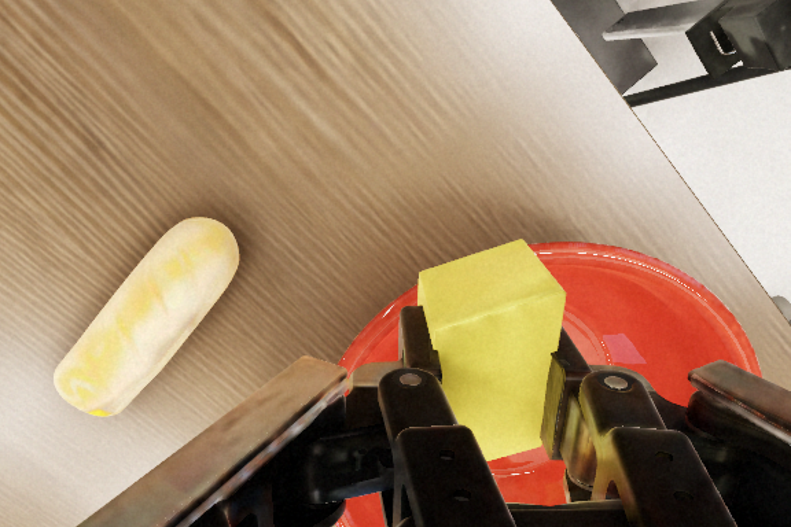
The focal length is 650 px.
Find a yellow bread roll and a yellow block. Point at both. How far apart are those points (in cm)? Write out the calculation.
Yellow bread roll: pixel (172, 288), depth ≈ 23.6 cm
Yellow block: pixel (486, 330), depth ≈ 13.7 cm
Offset across the image ≈ 9.6 cm
Depth offset = 23.6 − 13.7 = 9.9 cm
Distance = √(offset across the image² + depth offset²) = √(9.6² + 9.9²) = 13.8 cm
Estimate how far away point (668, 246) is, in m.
0.25
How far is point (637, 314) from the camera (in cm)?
24.2
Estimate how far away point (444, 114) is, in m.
0.23
